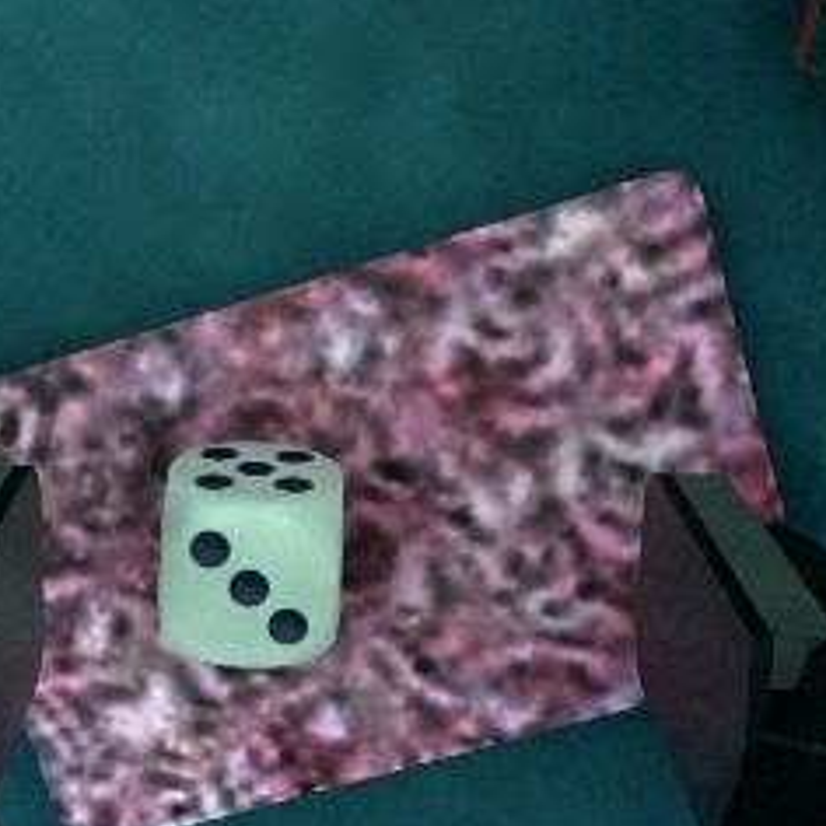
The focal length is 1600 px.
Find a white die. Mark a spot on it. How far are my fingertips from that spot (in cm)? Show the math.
Where the fingertips would meet: at (341, 573), depth ~ 15.1 cm
White die: at (253, 519), depth ~ 15.2 cm
Forward = object depth - fingertip depth = 15.2 - 15.1 = 0.1 cm
Right of the fingertips ~ -0.8 cm
Down from the fingertips ~ -0.5 cm
Total distance = sqrt(forward**2 + right**2 + down**2) = sqrt(0.1**2 + (-0.8)**2 + (-0.5)**2) = 0.9 cm
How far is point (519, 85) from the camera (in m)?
0.162
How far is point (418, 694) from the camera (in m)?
0.175
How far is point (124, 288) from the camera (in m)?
0.168
